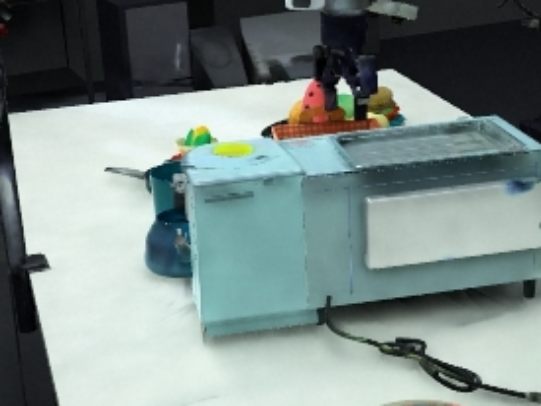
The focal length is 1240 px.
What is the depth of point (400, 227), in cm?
153.9
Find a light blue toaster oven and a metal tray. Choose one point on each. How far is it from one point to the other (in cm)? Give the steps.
Light blue toaster oven: at (252, 237), depth ≈ 152.0 cm
Metal tray: at (473, 138), depth ≈ 164.8 cm
Difference across the image ≈ 31.9 cm
Depth difference = 164.8 − 152.0 = 12.8 cm
Total distance = √(difference across the image² + depth difference²) = √(31.9² + 12.8²) = 34.4 cm
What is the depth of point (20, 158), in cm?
238.1
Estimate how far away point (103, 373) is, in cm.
150.2
